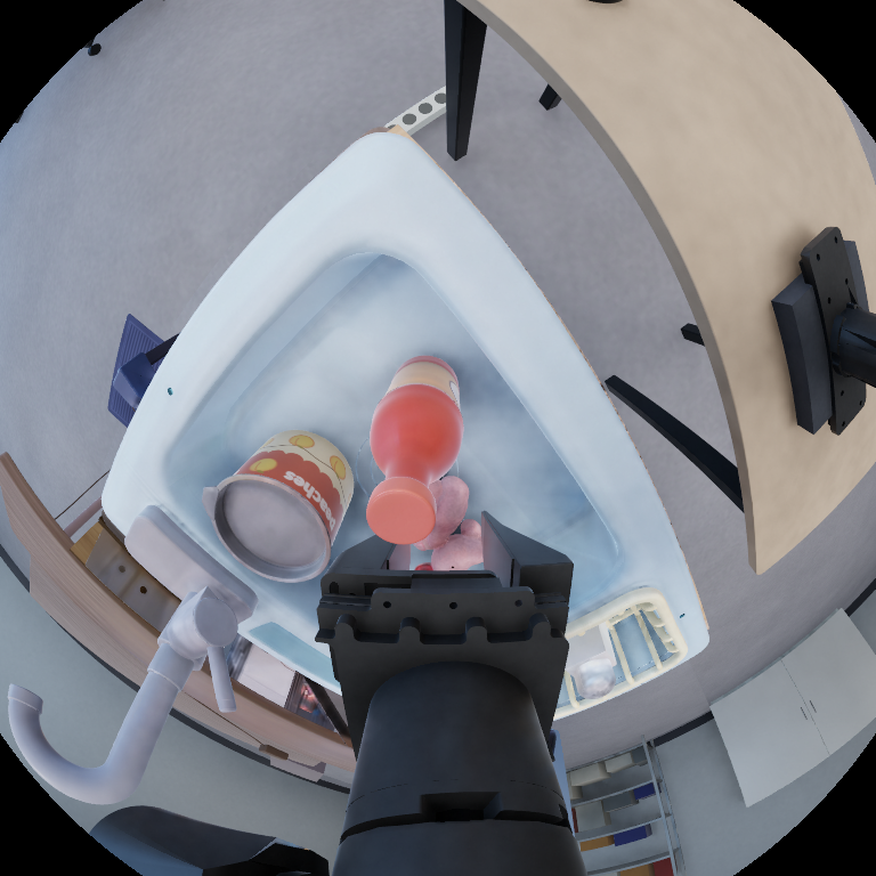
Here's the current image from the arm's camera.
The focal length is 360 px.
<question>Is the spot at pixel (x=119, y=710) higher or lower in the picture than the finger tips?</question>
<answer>lower</answer>
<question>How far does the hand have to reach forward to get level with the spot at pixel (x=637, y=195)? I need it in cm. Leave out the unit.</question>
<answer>0.9</answer>
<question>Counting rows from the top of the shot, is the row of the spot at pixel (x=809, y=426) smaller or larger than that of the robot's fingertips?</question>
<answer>smaller</answer>
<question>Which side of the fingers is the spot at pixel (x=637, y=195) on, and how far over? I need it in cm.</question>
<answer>13.7 right</answer>
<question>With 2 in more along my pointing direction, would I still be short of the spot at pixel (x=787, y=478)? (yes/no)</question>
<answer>yes</answer>
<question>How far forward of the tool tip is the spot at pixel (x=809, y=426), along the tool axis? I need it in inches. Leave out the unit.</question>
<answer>1.0</answer>
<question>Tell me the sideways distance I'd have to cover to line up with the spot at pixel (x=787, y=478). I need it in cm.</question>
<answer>38.1 right</answer>
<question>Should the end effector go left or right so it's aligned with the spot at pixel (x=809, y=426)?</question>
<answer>right</answer>
